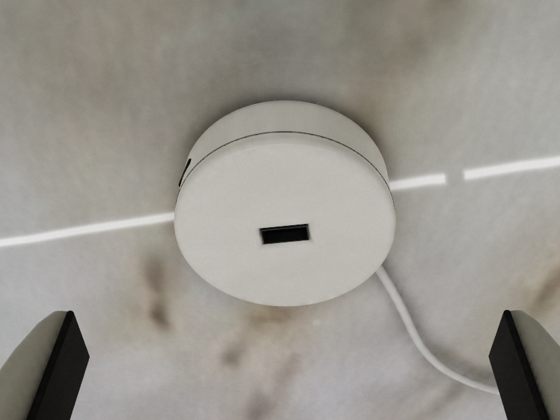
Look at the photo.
Query: In terms of depth, which comes first from the camera: the surface at (2, 224) or the white round docking station located at (249, 199)?
Result: the white round docking station located at (249, 199)
Query: How far back from the lens is the surface at (79, 419)? Measure in m.
Result: ~0.265 m
Query: The surface at (545, 311) is how far from the camera? Measure in m.
Result: ~0.214 m
Query: Estimate the distance between the camera and the surface at (112, 18). Measure in m.
Result: ~0.145 m
Query: what is distance between the white round docking station located at (249, 199) and the surface at (425, 281)
Measure in m.
Result: ~0.083 m
Query: How much distance separates the camera from the surface at (347, 178)? Measure in m.
Result: ~0.147 m
Query: Does the surface at (225, 259) or the surface at (425, 281) sit farther from the camera?
Result: the surface at (425, 281)
Query: If I drew a straight line from the surface at (79, 419) to the surface at (225, 259), how long would it be? Measure in m.
Result: ~0.146 m
